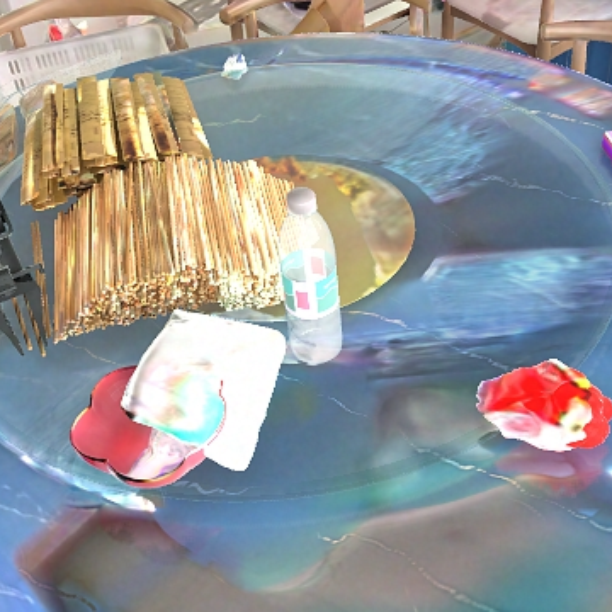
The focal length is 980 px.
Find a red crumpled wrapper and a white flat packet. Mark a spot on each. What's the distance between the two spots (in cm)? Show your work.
Red crumpled wrapper: pixel (543, 390), depth ≈ 113.4 cm
White flat packet: pixel (189, 378), depth ≈ 113.8 cm
Gap across the image ≈ 40.8 cm
Depth gap = 113.8 - 113.4 = 0.4 cm
Straight-line distance = √(gap across the image² + depth gap²) = √(40.8² + 0.4²) = 40.8 cm
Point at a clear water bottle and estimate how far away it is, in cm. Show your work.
Location: (315, 315)
Edge pixels: (282, 287), (336, 282)
Apparent span = √((336 - 282)² + (287 - 282)²) = 54 px
Physical span ≈ 6.4 cm
Distance from the camera = focal length × physical span / apparent span = 980 × 6.4 / 54 = 116.1 cm
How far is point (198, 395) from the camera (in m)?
1.12
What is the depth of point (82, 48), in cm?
230.8
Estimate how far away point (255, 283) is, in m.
1.29
